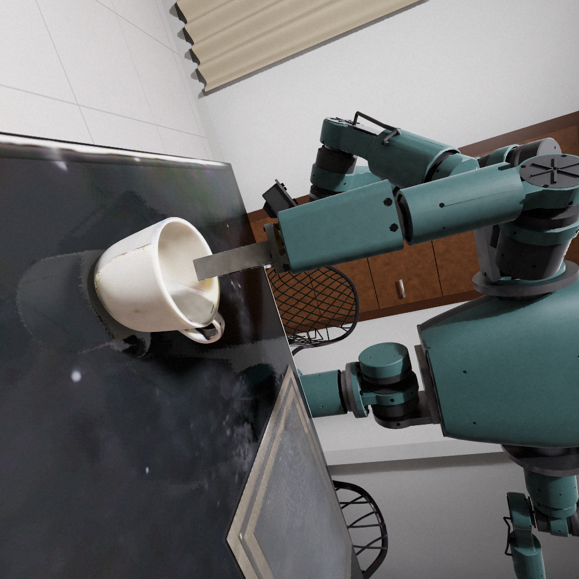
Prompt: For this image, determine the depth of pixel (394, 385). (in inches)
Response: 29.2 inches

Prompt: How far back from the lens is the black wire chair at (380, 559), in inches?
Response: 40.7 inches

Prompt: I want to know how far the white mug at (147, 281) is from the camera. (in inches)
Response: 9.3 inches

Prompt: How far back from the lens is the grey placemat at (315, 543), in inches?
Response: 22.1 inches

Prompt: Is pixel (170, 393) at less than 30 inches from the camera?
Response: yes

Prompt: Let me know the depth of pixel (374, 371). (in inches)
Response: 28.5 inches

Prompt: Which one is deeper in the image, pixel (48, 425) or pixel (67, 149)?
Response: pixel (67, 149)

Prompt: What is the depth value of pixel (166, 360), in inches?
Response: 12.6 inches

